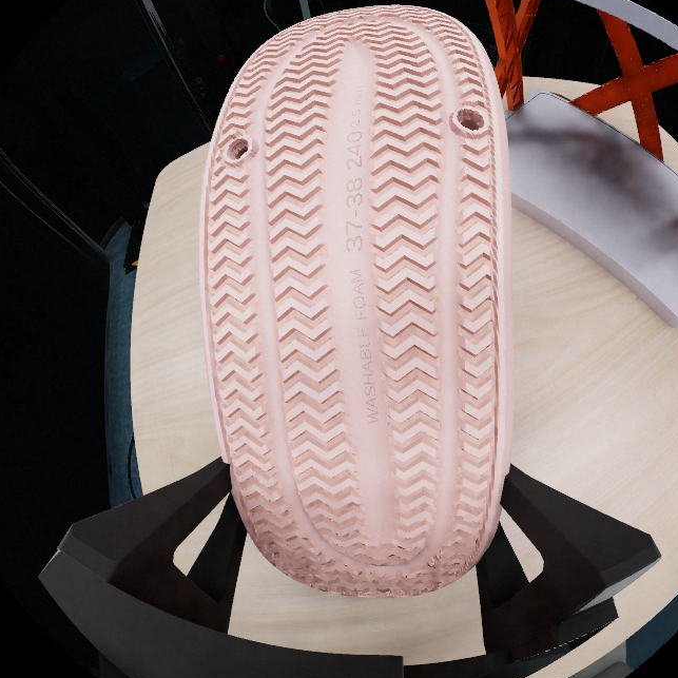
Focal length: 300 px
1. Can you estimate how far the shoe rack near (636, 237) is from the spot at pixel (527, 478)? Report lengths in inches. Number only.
9.1
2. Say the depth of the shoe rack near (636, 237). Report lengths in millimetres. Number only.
146
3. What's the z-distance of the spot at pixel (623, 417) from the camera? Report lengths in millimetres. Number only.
123
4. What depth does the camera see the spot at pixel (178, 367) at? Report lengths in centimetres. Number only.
19.3
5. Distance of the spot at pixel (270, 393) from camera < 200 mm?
yes
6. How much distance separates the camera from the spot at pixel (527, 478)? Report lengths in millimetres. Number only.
65
